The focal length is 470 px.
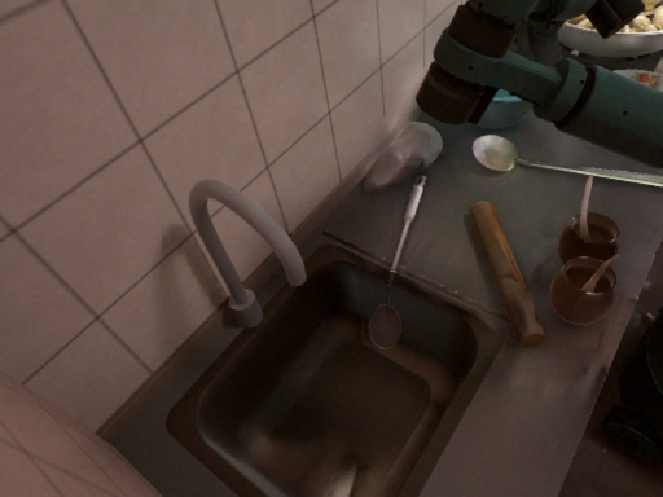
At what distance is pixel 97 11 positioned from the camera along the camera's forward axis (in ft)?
1.44

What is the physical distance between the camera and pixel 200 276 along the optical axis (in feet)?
2.28

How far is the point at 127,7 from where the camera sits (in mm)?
458

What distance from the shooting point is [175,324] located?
692 mm

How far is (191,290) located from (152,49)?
1.101 feet

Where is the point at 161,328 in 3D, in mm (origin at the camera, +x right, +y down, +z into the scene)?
(-245, 114, 671)

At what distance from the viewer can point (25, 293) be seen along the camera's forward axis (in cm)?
48.9

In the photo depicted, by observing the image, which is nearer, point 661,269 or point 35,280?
point 35,280

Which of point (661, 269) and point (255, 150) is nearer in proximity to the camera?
point (255, 150)

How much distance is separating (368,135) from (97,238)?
55.9cm

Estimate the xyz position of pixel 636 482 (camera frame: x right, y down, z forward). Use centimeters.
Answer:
(79.1, 60.6, 121.1)

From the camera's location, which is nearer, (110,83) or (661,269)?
(110,83)

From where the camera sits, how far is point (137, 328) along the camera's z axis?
2.084ft

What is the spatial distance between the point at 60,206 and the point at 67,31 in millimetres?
169

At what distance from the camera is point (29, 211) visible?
0.46 meters

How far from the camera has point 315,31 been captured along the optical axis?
0.69m

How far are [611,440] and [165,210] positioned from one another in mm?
1296
